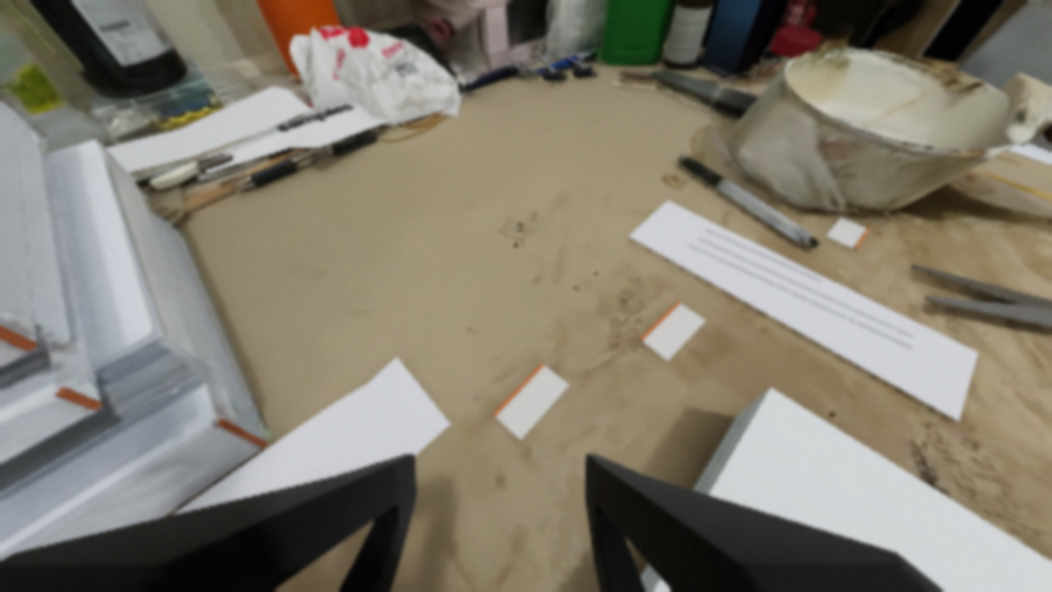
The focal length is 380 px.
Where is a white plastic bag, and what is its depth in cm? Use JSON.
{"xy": [352, 54], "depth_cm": 37.3}
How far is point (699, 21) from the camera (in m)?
0.412
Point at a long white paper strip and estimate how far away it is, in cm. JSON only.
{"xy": [913, 371], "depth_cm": 20.8}
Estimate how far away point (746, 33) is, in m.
0.405
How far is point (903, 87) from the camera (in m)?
0.321
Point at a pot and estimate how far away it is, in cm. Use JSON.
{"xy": [810, 146], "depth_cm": 26.9}
